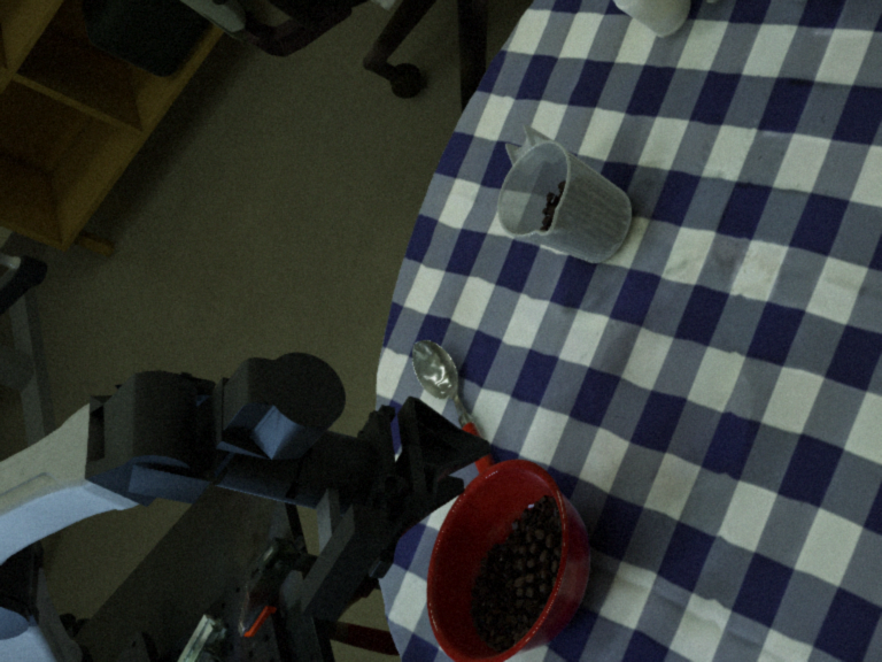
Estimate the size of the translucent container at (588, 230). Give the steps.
True size ≈ 11.1 cm
Edge pixels: (507, 173), (623, 239)
Size in pixels = √((623 − 507)² + (239 − 173)²) = 133 px
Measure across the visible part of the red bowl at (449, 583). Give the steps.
True size ≈ 16.0 cm
Edge pixels: (508, 459), (508, 658)
Size in pixels = 658 − 459 = 199 px
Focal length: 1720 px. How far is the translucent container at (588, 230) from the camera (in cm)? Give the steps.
Depth = focal length × true size ÷ size in pixels = 1720 × 11.1 ÷ 133 = 143.5 cm
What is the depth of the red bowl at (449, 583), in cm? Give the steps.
Depth = focal length × true size ÷ size in pixels = 1720 × 16.0 ÷ 199 = 138.3 cm
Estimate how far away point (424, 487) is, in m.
1.193
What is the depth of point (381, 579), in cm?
152.9
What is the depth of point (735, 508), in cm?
123.3
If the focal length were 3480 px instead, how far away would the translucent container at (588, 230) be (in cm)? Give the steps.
Depth = focal length × true size ÷ size in pixels = 3480 × 11.1 ÷ 133 = 290.4 cm
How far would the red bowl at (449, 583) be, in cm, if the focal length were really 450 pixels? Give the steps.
Depth = focal length × true size ÷ size in pixels = 450 × 16.0 ÷ 199 = 36.2 cm
